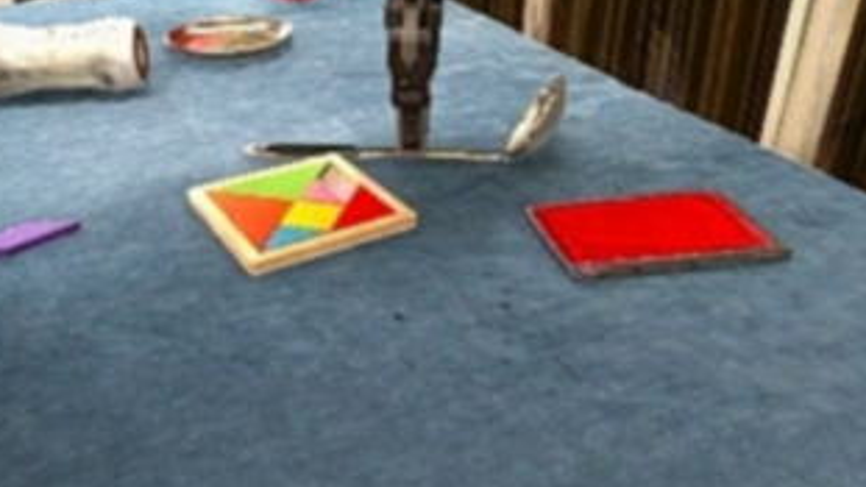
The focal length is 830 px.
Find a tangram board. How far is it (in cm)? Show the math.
Location: (338, 173)
Edge pixels: (215, 233), (384, 191)
Apparent span = √((384 − 215)² + (233 − 191)²) = 174 px
Physical span ≈ 11.7 cm
Depth = focal length × physical span ÷ apparent span = 830 × 11.7 ÷ 174 = 55.8 cm
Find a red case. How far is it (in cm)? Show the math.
Location: (597, 224)
Edge pixels: (540, 244), (762, 224)
Apparent span = √((762 − 540)² + (244 − 224)²) = 223 px
Physical span ≈ 13.9 cm
Depth = focal length × physical span ÷ apparent span = 830 × 13.9 ÷ 223 = 51.7 cm
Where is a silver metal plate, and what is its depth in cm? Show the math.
Location: (221, 43)
Edge pixels: (164, 38), (286, 38)
Apparent span = 286 − 164 = 122 px
Physical span ≈ 13.0 cm
Depth = focal length × physical span ÷ apparent span = 830 × 13.0 ÷ 122 = 88.4 cm
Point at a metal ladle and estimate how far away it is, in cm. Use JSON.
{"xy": [547, 98], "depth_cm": 64.1}
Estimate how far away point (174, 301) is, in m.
0.477
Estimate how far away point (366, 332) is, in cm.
44.6
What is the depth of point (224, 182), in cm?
59.0
